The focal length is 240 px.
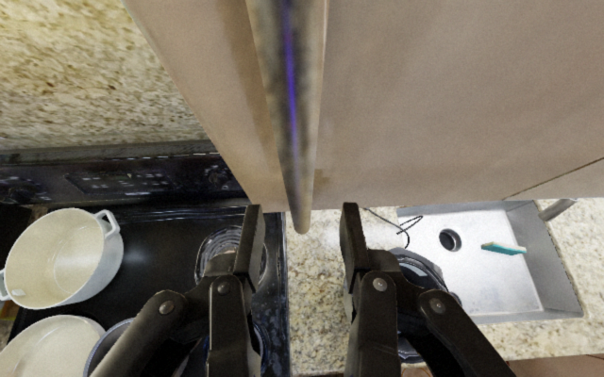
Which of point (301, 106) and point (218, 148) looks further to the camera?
point (218, 148)

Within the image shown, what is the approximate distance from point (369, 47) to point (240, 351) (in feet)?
0.322

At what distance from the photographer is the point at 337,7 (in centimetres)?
6.2

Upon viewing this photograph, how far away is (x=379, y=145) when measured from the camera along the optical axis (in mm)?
129

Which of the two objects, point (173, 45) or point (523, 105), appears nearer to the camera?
point (173, 45)

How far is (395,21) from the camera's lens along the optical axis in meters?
0.067

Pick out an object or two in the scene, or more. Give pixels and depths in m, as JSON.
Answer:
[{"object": "cabinet door", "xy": [594, 178], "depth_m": 0.197}, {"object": "cream pot", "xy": [77, 257], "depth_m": 0.719}, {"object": "burner knob", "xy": [15, 194], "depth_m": 0.559}]

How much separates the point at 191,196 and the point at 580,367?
5.320ft

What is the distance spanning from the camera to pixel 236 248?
2.532ft

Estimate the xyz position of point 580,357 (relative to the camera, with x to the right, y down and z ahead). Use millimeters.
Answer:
(1103, 670, 940)

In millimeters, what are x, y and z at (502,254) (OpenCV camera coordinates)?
(792, 259, 940)

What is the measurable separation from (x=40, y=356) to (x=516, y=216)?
5.316 feet

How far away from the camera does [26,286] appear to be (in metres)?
0.634

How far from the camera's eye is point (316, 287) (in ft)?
2.471

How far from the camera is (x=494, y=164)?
161mm

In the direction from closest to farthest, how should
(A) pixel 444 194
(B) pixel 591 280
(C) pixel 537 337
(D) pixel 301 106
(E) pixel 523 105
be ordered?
(D) pixel 301 106 < (E) pixel 523 105 < (A) pixel 444 194 < (C) pixel 537 337 < (B) pixel 591 280

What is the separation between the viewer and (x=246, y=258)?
9.5 cm

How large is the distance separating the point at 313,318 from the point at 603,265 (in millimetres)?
957
